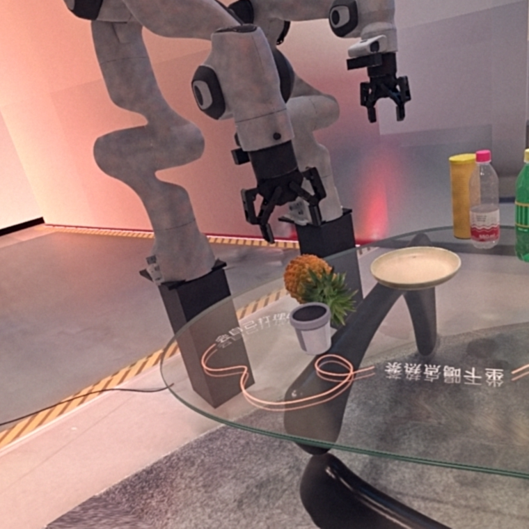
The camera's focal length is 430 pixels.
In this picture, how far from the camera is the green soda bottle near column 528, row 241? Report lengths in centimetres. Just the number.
88.5
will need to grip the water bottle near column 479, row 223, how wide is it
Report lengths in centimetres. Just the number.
6.2
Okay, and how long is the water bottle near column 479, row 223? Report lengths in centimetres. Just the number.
22.3
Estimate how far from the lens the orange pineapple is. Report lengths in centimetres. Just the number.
79.5
